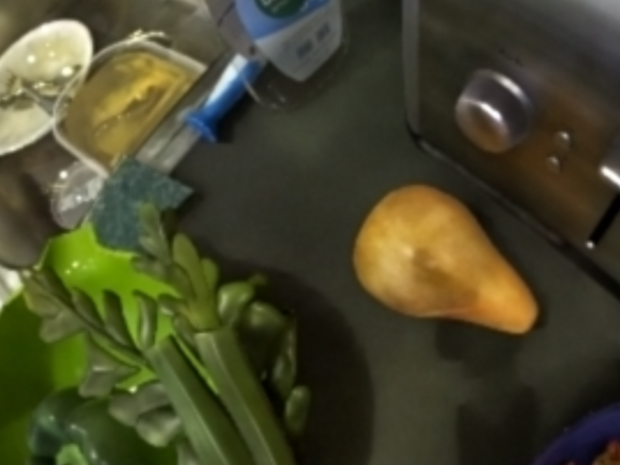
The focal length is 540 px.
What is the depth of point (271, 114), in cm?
37.8
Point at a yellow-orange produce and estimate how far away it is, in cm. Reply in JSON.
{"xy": [417, 269], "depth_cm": 25.4}
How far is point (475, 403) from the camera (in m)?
0.282
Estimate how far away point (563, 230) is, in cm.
25.1
